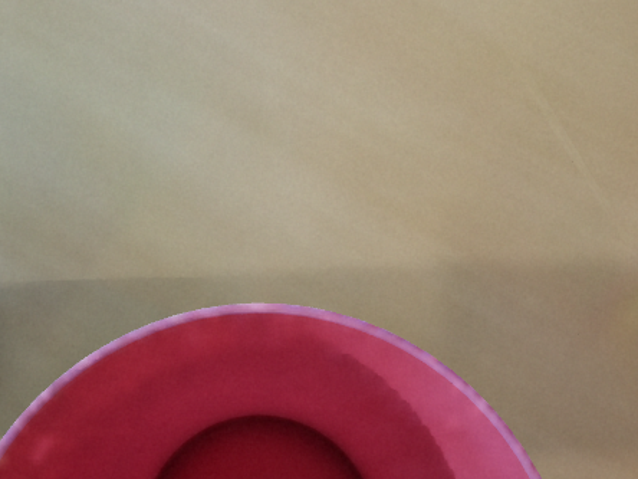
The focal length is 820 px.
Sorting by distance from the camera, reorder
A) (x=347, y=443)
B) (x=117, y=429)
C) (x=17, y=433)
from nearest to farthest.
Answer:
(x=17, y=433) < (x=117, y=429) < (x=347, y=443)

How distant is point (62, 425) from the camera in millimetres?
108

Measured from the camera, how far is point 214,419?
0.173 m

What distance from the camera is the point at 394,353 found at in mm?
106

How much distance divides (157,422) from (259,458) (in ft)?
0.125

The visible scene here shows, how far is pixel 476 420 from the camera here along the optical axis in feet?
0.348

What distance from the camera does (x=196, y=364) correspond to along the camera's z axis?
4.84 inches

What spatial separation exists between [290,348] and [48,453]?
0.037m

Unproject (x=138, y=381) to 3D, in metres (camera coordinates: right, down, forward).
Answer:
(-0.026, 0.021, 0.117)

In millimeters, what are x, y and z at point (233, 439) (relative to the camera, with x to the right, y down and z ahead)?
(-19, 44, 178)

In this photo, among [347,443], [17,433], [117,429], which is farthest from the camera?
[347,443]

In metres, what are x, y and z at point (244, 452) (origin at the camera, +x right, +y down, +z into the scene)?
(-0.016, 0.046, 0.178)

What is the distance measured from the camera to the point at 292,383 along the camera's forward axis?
144mm

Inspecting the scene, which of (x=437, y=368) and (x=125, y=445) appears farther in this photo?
(x=125, y=445)

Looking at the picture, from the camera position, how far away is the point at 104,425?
123 mm

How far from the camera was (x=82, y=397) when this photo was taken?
0.351 feet

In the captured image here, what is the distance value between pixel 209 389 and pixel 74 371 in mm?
46

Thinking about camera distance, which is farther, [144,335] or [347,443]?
[347,443]

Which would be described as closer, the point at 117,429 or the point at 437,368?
the point at 437,368

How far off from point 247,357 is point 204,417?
0.048m

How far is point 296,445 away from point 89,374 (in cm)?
8.5

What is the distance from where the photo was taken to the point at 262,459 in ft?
0.582
